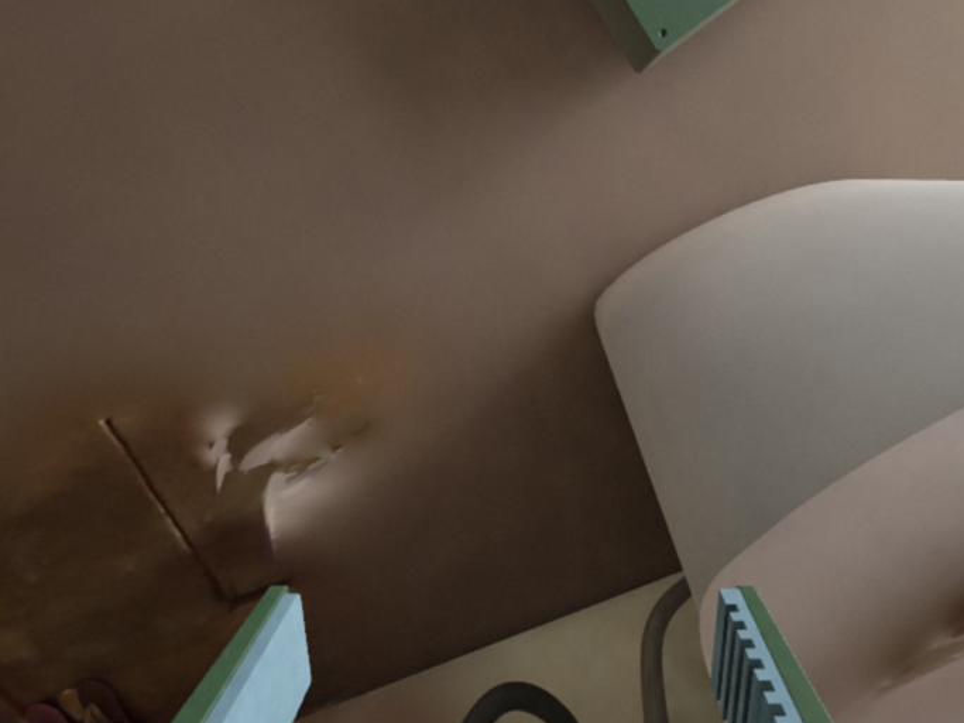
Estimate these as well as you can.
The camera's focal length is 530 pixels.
Question: In this picture, how far from the camera is the surface at (781, 517), in centimeters? Digits only.
Answer: 34.1

Question: Project the fingertip-to-surface at (741, 372) vector onto the approach axis: how long is it, in centimeters? Digits only.
Answer: 38.4

Question: Is the surface at (741, 372) rightward of where the gripper currently is?
Answer: yes

Question: Is the surface at (781, 517) on the gripper's right or left side?
Answer: right

Question: Depth of the surface at (727, 387) from the viewer, in centimeters? Digits only.
Answer: 49.9

Question: So is the surface at (727, 387) left of the fingers, or right of them?
Answer: right

